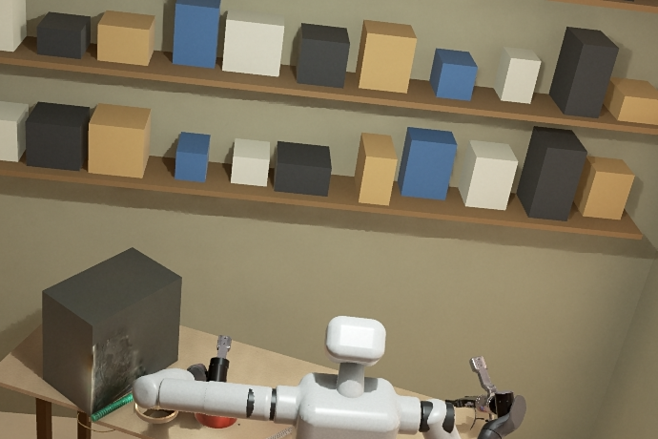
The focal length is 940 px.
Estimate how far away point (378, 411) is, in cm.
236.0
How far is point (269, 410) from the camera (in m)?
2.404
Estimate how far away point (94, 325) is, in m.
2.806
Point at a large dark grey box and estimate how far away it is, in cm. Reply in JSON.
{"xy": [132, 331], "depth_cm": 297.7}
